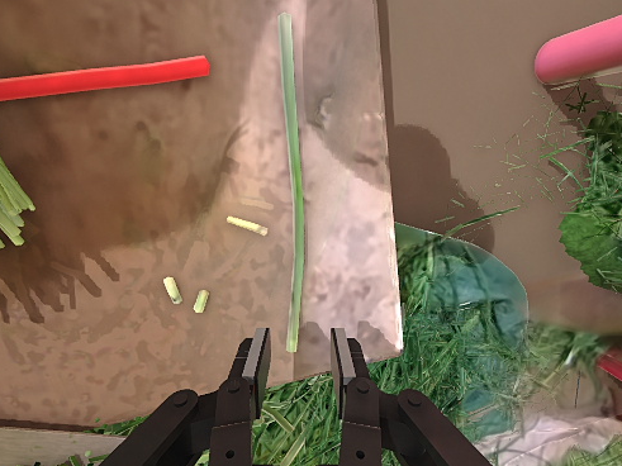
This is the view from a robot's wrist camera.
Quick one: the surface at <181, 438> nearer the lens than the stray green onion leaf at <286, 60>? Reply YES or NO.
YES

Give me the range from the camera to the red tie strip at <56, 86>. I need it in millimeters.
167 mm

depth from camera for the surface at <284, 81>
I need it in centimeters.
18.6 cm

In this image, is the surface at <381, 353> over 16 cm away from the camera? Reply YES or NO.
YES

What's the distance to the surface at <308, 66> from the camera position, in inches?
7.4 in

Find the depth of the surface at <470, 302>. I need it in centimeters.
59.3 cm

